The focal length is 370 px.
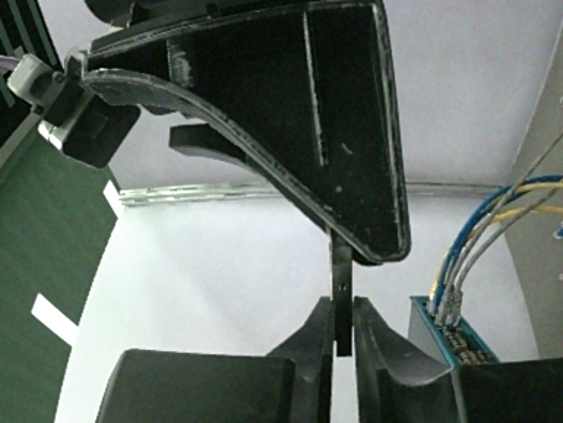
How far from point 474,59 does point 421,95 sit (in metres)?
0.129

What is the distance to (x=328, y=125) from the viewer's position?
113 mm

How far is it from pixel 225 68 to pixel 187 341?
2.024ft

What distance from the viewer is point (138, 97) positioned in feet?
0.392

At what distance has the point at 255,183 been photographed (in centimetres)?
86.2

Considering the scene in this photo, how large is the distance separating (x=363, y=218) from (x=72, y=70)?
0.158m

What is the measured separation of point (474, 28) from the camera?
1.768 feet

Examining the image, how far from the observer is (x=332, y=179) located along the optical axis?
11.0cm

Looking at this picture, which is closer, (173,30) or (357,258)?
(173,30)

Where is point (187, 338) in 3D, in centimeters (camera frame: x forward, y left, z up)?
(64.7, 18.1, -23.3)

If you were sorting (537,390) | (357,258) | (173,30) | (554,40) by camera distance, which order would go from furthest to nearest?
(554,40), (357,258), (173,30), (537,390)

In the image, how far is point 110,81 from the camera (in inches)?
4.27

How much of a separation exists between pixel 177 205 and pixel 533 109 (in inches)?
33.41

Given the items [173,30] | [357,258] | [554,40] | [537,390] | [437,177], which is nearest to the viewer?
[537,390]

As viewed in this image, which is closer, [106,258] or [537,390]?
[537,390]

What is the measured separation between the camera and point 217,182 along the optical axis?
2.894 feet

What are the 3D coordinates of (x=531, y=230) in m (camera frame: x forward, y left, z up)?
(0.590, -0.477, -0.022)

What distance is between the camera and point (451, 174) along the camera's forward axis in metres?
0.797

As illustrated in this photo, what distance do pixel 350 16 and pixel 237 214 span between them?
75.8 centimetres

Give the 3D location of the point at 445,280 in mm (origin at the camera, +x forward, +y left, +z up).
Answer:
(360, -175, -71)

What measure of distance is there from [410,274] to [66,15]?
857mm

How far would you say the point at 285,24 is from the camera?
4.15 inches

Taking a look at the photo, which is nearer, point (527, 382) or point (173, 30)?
point (527, 382)
